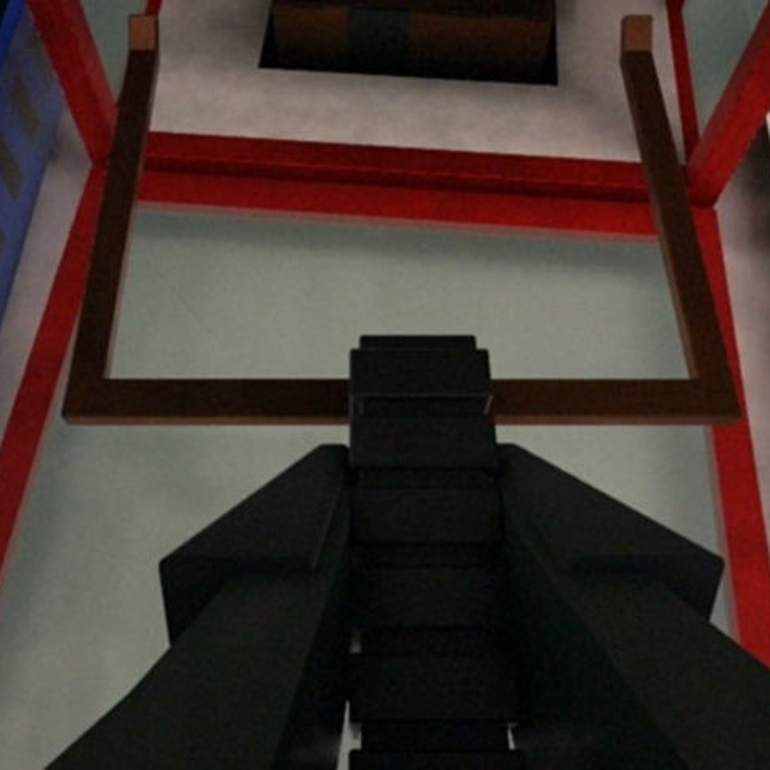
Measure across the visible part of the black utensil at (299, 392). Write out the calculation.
Actual size ≈ 9.2 cm
Edge pixels: (64, 392), (736, 392)
Size in the image = 736 − 64 = 672 px
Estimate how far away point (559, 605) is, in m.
0.060
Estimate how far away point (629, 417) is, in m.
0.111
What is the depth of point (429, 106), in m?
0.212
